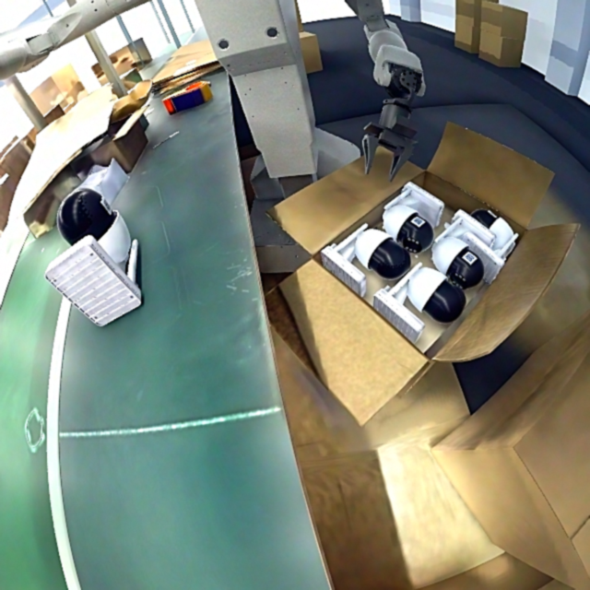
Measured point to point, the small multicolored block near column 181, row 98 and the spot at column 365, row 522 are 161.1 cm apart.
Measured point to point, the spot at column 324, row 254 and the spot at column 191, row 400 are 53.7 cm apart.
Measured point to point, the spot at column 16, row 445 and the spot at column 577, row 211 are 262.1 cm apart.
Measured point to point, the spot at column 589, row 356 and the spot at column 177, row 208 are 89.2 cm apart.
The range from the camera to the small multicolored block near column 181, row 98 is 81.8 cm.
The distance from the camera to the spot at column 177, row 208 is 54.7 cm.
From the lens, the spot at column 191, row 400 is about 34.4 cm away.
Relative to the camera, the spot at column 365, row 522 sits at a depth of 77.6 cm.
